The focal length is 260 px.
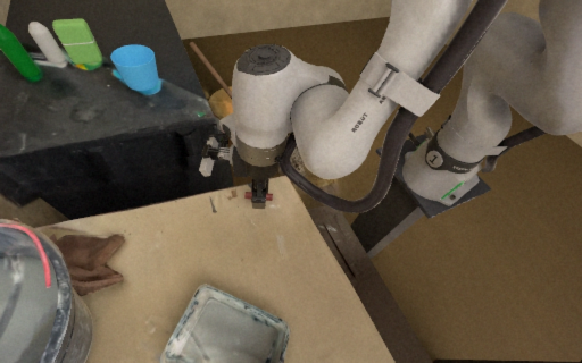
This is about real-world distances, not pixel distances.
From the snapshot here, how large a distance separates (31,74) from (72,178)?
14.00 inches

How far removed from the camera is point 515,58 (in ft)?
1.41

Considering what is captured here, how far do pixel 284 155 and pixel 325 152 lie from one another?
0.15m

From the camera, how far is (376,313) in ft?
2.54

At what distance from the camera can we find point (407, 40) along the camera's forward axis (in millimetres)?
244

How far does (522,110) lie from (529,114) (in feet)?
0.04

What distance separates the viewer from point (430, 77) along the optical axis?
10.20 inches

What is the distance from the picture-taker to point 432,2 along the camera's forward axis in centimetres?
22.7

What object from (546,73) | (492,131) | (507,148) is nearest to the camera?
(546,73)

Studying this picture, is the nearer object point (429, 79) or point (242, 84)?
point (429, 79)

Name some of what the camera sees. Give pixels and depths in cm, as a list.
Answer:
- white bottle (50, 47): 84.5 cm
- blue cup (135, 73): 80.2 cm
- light green container (75, 35): 82.7 cm

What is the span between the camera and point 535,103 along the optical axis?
1.350 feet

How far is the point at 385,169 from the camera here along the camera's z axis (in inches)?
13.70

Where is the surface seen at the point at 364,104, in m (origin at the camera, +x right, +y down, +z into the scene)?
(0.081, -0.084, 0.285)

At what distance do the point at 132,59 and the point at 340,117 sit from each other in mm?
886

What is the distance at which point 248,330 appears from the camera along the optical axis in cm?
47.3

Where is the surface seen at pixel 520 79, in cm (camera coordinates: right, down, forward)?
(37.5, -16.7, 42.4)

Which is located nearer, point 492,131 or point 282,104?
point 282,104
